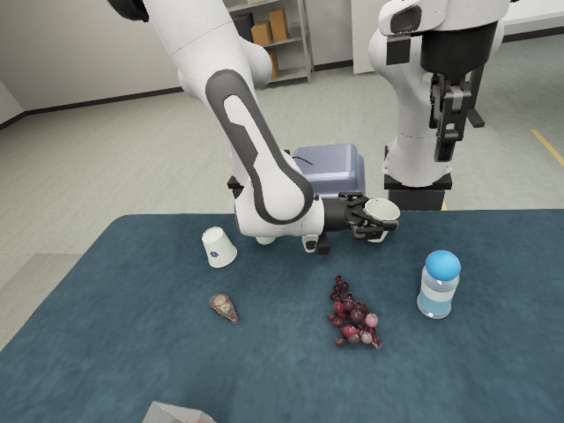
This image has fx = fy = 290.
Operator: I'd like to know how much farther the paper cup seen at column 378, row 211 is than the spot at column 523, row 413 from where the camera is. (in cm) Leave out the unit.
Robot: 27.5
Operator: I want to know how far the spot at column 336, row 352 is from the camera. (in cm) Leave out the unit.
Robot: 53.6
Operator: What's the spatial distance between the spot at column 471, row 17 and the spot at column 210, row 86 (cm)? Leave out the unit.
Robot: 31.5
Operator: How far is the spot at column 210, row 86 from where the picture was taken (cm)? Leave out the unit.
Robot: 41.2
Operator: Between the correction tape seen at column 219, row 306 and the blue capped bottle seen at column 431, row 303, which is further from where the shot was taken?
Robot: correction tape
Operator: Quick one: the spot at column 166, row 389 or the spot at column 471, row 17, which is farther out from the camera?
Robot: spot at column 166, row 389
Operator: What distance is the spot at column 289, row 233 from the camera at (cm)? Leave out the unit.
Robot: 61.0
